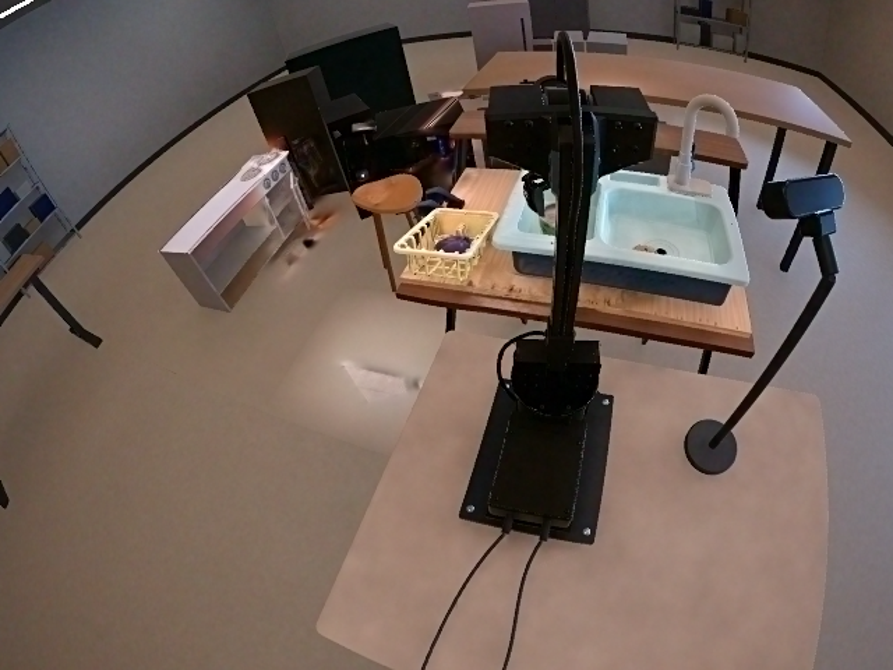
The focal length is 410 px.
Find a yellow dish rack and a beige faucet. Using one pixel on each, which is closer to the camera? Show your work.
Yellow dish rack: pixel (455, 224), depth ≈ 73.7 cm
Beige faucet: pixel (687, 154), depth ≈ 56.8 cm
Depths: 56.8 < 73.7
Answer: beige faucet
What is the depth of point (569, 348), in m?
0.380
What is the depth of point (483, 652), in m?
0.349
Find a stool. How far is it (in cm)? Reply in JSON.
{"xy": [395, 191], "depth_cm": 148.5}
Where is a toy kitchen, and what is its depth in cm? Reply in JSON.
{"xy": [214, 278], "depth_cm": 195.3}
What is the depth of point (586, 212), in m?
0.243
